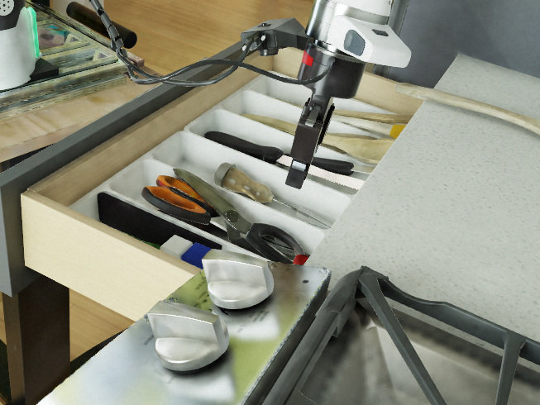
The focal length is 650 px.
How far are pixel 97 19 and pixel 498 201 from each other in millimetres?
858

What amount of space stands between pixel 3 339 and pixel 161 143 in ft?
3.036

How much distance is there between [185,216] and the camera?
78.4cm

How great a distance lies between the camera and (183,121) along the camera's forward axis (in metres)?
0.955

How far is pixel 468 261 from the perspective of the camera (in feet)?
2.009

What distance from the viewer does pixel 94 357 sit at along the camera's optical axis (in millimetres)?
469

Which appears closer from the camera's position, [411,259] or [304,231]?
[411,259]

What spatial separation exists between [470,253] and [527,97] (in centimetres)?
44.1

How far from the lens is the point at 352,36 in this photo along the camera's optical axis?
692 mm

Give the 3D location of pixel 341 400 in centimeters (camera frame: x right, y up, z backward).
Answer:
(5.1, -14.2, -47.1)

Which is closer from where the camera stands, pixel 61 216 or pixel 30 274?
pixel 61 216

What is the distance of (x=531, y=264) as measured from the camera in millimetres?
623

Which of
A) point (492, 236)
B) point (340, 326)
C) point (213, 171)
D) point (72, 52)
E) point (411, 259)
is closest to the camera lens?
point (340, 326)

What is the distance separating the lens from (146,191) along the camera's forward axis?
2.563 feet

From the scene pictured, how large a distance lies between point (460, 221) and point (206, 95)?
0.475 meters

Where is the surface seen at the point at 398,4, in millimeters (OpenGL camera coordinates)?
(218, 337, -1083)

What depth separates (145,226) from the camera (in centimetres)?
79.0
